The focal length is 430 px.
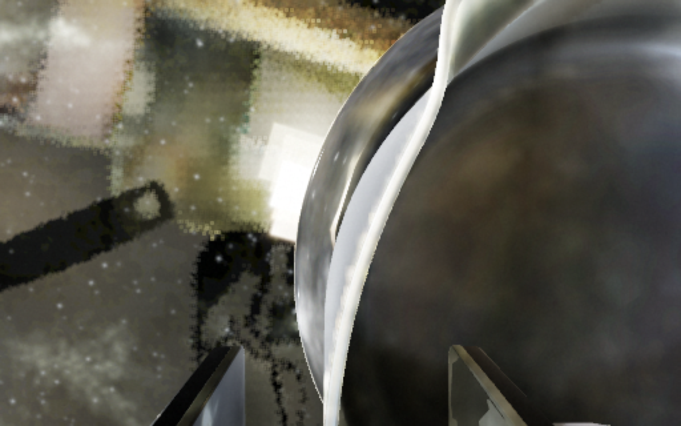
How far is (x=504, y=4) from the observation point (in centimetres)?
7.1

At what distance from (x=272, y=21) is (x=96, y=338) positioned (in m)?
0.140

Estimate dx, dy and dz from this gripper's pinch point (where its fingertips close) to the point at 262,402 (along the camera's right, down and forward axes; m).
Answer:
(-0.032, 0.038, 0.079)

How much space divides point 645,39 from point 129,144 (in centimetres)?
18.9

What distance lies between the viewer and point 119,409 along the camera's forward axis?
169 millimetres

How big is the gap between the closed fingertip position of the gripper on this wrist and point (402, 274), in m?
0.066

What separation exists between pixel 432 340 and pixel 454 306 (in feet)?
0.046

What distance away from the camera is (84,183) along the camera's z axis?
0.542 ft

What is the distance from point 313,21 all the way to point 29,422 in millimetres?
190

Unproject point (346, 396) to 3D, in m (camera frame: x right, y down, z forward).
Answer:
(0.002, 0.062, 0.147)

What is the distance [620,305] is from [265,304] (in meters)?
0.131

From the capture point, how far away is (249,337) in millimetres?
169

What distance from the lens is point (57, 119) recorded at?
0.164 m

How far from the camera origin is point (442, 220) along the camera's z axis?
0.499 feet

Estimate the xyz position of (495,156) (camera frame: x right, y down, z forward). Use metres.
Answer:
(0.055, -0.020, 0.152)

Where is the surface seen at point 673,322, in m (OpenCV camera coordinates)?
(0.120, 0.040, 0.155)

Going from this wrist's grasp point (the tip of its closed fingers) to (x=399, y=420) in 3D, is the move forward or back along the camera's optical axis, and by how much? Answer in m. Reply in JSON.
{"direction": "forward", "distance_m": 0.063}

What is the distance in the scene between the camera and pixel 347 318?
0.206 ft

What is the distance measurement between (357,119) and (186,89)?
6.6 centimetres

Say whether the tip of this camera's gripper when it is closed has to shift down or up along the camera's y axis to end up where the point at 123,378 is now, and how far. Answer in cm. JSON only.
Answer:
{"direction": "down", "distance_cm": 2.7}

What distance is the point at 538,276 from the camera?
0.154 m

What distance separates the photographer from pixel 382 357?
153 millimetres
